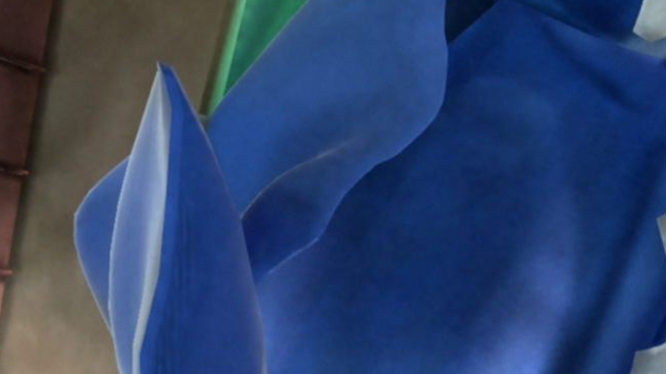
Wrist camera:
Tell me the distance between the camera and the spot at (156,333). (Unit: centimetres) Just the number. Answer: 9.8
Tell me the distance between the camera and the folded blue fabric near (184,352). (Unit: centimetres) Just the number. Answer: 10.5
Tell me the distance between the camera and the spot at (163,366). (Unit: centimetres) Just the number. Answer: 10.0
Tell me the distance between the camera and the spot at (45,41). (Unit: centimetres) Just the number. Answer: 99.7
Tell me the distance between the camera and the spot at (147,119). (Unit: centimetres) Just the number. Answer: 15.0
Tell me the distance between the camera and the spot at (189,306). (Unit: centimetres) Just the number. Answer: 10.4
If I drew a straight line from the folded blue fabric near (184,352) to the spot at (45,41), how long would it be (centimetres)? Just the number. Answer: 97.2
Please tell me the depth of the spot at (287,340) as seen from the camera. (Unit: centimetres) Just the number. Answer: 46.9
